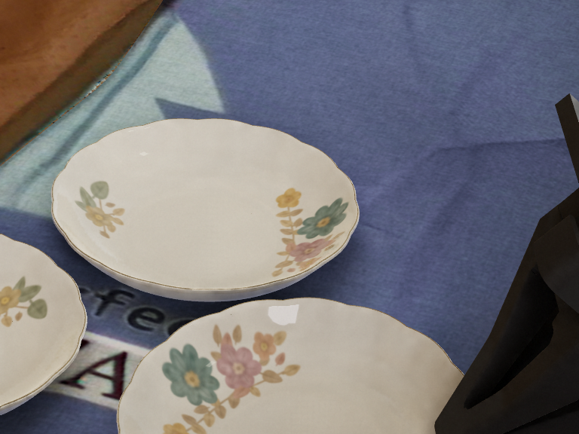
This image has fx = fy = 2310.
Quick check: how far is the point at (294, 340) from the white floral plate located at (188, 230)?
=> Roughly 0.113 metres in a straight line.
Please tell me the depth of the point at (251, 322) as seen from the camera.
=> Estimated at 0.762 metres.
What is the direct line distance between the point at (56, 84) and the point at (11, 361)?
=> Straight line: 0.186 metres.
